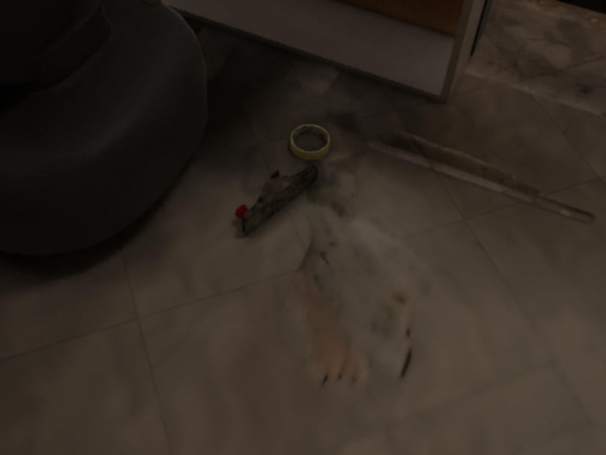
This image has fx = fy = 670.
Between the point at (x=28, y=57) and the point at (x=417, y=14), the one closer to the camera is the point at (x=28, y=57).
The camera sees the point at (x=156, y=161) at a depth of 1.17 metres.
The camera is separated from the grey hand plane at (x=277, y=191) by 1.28 metres.
